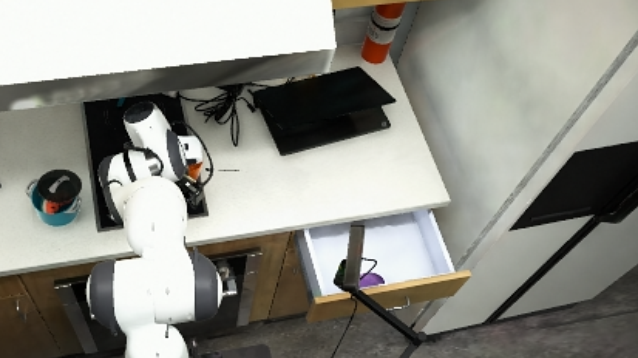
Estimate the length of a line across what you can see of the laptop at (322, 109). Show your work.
Real span ≈ 37.1 cm
Endpoints: (265, 124), (389, 93)
Apparent span = sqrt((389 - 265)^2 + (124 - 93)^2) = 128 px
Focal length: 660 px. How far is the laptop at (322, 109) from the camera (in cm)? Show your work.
Distance = focal length * real span / apparent span = 660 * 37.1 / 128 = 191.3 cm
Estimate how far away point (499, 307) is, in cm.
240.4
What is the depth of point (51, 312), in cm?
203.0
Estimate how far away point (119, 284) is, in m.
1.03
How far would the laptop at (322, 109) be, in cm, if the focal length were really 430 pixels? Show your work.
Distance = focal length * real span / apparent span = 430 * 37.1 / 128 = 124.6 cm
